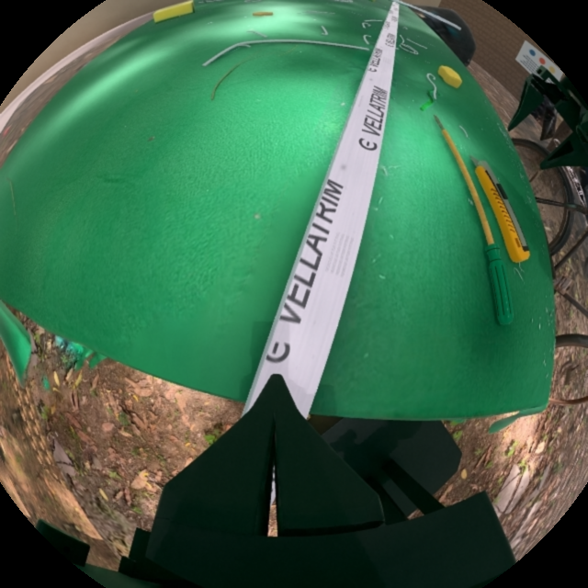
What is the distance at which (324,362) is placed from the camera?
0.145m

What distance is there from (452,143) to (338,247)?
0.252m

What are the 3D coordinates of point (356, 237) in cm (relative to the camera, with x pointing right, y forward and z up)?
(4.5, 16.3, 4.0)

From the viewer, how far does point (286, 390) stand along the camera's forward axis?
85mm

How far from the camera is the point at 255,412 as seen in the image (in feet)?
0.220

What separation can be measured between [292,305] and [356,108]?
21.9cm

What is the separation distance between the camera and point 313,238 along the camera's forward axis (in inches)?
6.33

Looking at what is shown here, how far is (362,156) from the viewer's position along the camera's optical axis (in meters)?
0.180

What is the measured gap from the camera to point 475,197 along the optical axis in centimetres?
20.9

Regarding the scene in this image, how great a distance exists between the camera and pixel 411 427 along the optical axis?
686 mm

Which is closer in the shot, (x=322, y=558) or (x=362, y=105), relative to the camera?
(x=322, y=558)

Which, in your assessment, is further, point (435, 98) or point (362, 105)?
point (435, 98)

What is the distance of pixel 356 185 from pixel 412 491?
29.83 inches

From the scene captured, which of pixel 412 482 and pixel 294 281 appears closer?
pixel 294 281

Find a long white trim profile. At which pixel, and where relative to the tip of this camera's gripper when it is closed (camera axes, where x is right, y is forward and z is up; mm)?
[331, 242], offset (34, 54, 77)

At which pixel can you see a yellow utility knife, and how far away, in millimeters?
[522, 251], 194 millimeters

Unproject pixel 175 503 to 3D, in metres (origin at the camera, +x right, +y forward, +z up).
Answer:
(-0.021, 0.028, -0.038)

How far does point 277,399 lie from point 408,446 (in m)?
0.883

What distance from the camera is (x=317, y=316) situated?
150 millimetres
